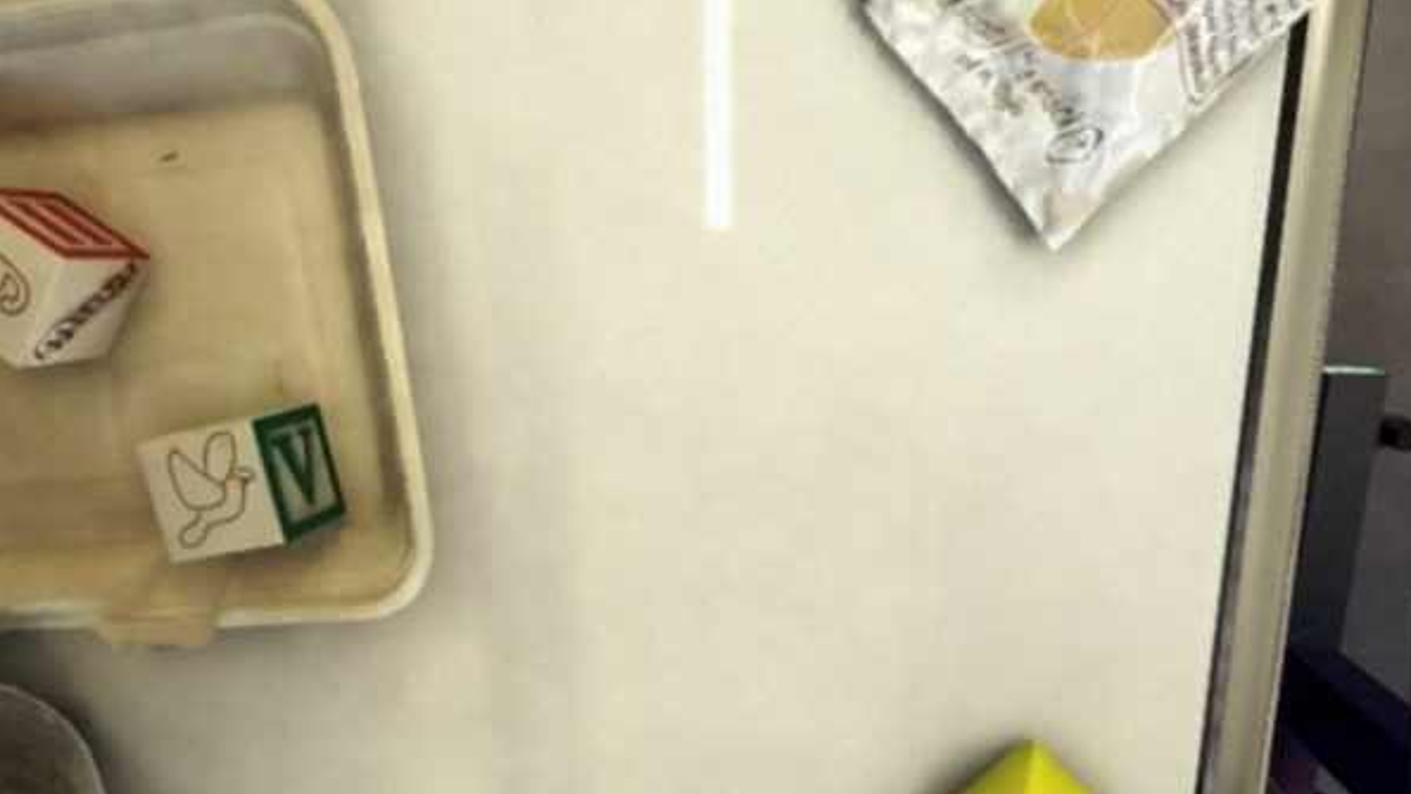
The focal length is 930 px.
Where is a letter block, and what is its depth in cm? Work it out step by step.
Position in the image: (226, 471)
Edge pixels: (226, 420), (258, 546)
Span in pixels = sqrt((258 - 226)^2 + (546 - 420)^2) = 130 px
Physical span: about 3.1 cm
Distance from the camera = focal length * physical span / span in pixels = 930 * 3.1 / 130 = 22.2 cm
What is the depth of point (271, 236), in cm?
23.3
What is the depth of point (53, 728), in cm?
26.1
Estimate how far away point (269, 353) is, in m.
0.240
